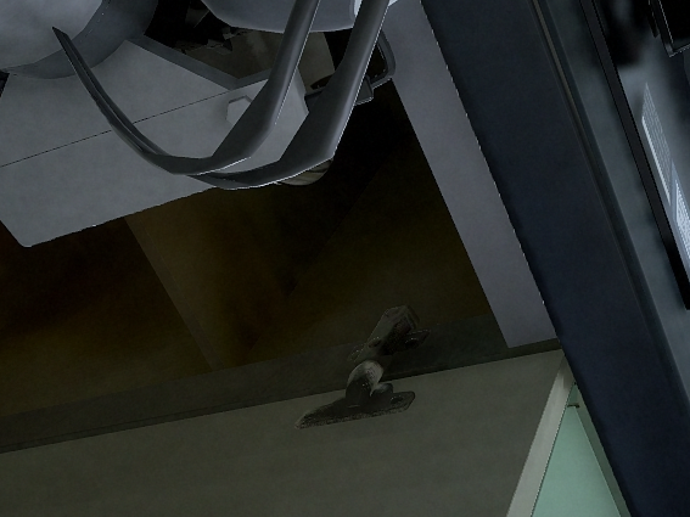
**Question:** camera to the spot at pixel (302, 241) distance pls
Answer in a sentence.
**Answer:** The camera sees the spot at pixel (302, 241) at a depth of 64.6 cm.

**Question:** Depth-wise, the spot at pixel (299, 436) or the spot at pixel (208, 124): which comes first? Answer in a sentence.
**Answer:** From the camera's viewpoint, the closer of the spot at pixel (299, 436) and the spot at pixel (208, 124) is the spot at pixel (208, 124).

**Question:** How far is the spot at pixel (38, 185) from where the picture was taken? Answer in a sentence.
**Answer:** Looking through the camera, the spot at pixel (38, 185) is about 34.1 cm away.

**Question:** Please tell me the depth of the spot at pixel (93, 119) as seen from the camera. Answer in a sentence.
**Answer:** The spot at pixel (93, 119) sits 33.0 cm from the camera.

**Question:** If I'm looking through this camera, how far away is the spot at pixel (240, 354)? Answer in a sentence.
**Answer:** The image puts the spot at pixel (240, 354) at a depth of 54.7 cm.

**Question:** What's the camera depth reading for the spot at pixel (170, 254)? Answer in a sentence.
**Answer:** From the viewpoint of this photo, the spot at pixel (170, 254) is 51.0 cm away.

**Question:** how far is it the spot at pixel (38, 185) to the spot at pixel (240, 354)
Answer in a sentence.
**Answer:** As the crow flies, the spot at pixel (38, 185) to the spot at pixel (240, 354) is 23.3 cm.

